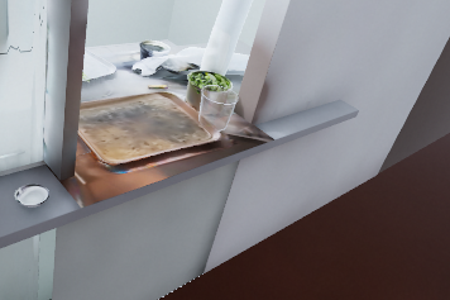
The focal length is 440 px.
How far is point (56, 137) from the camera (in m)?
1.135
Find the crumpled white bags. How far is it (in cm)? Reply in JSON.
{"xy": [186, 61], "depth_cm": 181.4}
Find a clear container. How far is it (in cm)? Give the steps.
Location: (207, 109)
Edge pixels: (201, 102), (232, 112)
Size in pixels = √((232 - 201)² + (112 - 102)²) = 33 px
Physical size ≈ 11.3 cm
Depth = focal length · physical size / size in pixels = 440 · 11.3 / 33 = 150.7 cm
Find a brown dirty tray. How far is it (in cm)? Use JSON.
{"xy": [170, 123], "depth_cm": 154.6}
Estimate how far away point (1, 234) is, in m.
1.000
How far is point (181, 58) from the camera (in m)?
1.818
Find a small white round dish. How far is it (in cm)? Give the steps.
Location: (29, 196)
Edge pixels: (15, 195), (48, 195)
Size in pixels = 48 - 15 = 33 px
Physical size ≈ 7.7 cm
Depth = focal length · physical size / size in pixels = 440 · 7.7 / 33 = 102.7 cm
